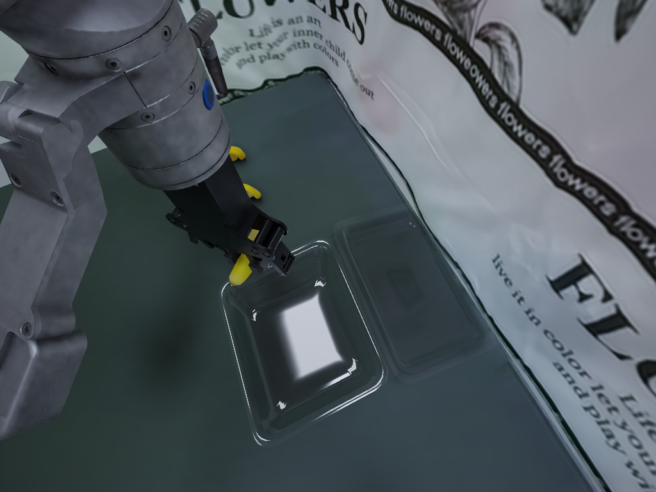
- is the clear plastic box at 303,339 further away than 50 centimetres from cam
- No
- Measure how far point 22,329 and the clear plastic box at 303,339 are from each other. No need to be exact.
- I'd say 26 centimetres.
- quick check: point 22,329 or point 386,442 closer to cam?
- Going with point 22,329.
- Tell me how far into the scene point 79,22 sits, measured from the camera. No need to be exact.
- Looks like 11 centimetres.
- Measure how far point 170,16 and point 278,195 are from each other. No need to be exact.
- Looks like 33 centimetres.
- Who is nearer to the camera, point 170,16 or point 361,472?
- Point 170,16 is closer to the camera.
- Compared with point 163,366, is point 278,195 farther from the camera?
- Yes
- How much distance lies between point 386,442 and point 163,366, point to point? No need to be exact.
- About 23 centimetres.
